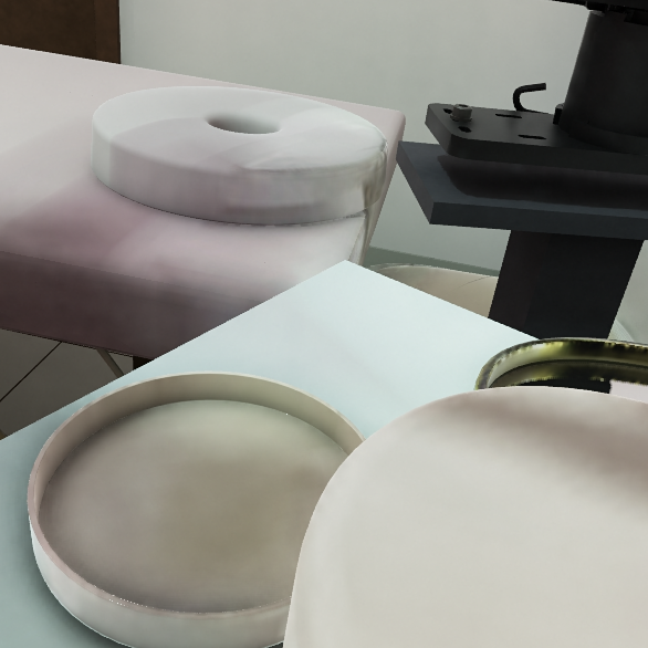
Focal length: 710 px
Guess how far the round cushion at 133,147 is from the lens. In centimetres, please. Roughly is fine. Spell it out. Answer: Sixty-four centimetres.
Check the photo: how much farther is the spot at pixel 208,280 than the spot at pixel 623,52? In centimetres, please. Roughly is fine. Spell it out. Answer: Twenty centimetres.
Estimate how far from the lens the spot at pixel 13,625 is. In centimetres, please. Roughly is fine. Spell it out. Answer: Fifteen centimetres.
At what distance from the camera does the spot at pixel 117,68 appear? In centimetres, please. Roughly is fine. Spell it out. Answer: One hundred ten centimetres.
Would the spot at pixel 194,561 be more than 30 centimetres from the camera in this shot? True or false? Answer: False.
Distance from camera: which is greater, the spot at pixel 275,220 or the spot at pixel 375,446? Answer: The spot at pixel 275,220.
